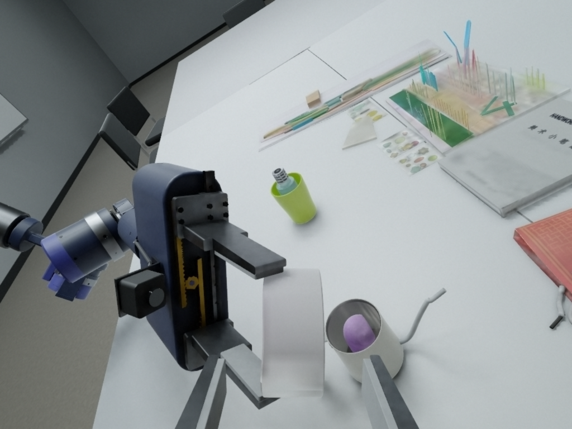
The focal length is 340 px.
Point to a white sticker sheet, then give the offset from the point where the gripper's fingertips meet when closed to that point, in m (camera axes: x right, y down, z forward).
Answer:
[396,148], offset (0.242, -0.217, 0.598)

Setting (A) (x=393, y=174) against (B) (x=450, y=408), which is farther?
(A) (x=393, y=174)

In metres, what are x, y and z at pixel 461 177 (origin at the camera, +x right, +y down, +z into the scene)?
(0.302, -0.064, 0.582)

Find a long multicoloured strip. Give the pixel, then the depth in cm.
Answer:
(282, 127), 108.2 cm

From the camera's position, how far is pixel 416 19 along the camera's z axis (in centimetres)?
120.5

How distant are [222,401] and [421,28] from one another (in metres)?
1.31

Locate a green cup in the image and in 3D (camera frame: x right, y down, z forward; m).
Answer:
[296, 199], at (0.021, -0.030, 0.671)

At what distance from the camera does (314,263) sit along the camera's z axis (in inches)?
24.68

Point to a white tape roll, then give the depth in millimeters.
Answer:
[302,295], 162 millimeters

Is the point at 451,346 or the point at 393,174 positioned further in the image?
the point at 393,174

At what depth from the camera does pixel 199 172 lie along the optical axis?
241 mm

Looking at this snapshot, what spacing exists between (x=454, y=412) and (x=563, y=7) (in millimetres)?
989

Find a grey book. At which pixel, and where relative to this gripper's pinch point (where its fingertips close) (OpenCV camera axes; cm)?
[527,144], offset (40.2, -18.8, 42.0)

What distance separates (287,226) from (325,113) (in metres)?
0.46

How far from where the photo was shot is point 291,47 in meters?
1.71

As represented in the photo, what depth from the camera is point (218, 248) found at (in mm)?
197

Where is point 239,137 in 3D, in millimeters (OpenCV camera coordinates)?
(-166, -278, 1214)

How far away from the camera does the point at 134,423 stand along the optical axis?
1.858 feet

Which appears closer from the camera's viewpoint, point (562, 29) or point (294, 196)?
point (294, 196)

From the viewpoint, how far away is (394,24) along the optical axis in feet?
4.18

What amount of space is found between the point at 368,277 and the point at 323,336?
419 millimetres

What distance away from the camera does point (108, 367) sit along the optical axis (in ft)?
2.27
